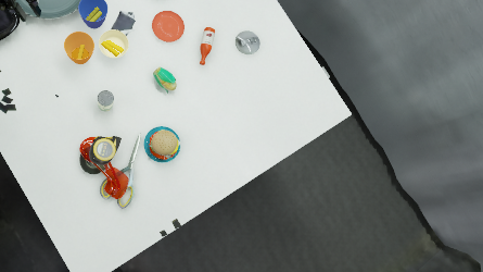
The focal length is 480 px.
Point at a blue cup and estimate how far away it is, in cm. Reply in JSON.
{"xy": [87, 3], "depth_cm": 130.4}
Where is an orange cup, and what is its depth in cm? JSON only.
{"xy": [79, 38], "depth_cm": 128.4}
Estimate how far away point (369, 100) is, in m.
2.07
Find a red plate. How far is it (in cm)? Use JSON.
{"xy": [172, 32], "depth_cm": 136.7}
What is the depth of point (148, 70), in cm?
134.1
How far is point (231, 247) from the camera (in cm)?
204.7
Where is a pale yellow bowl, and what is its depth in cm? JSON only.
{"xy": [114, 34], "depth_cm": 132.4}
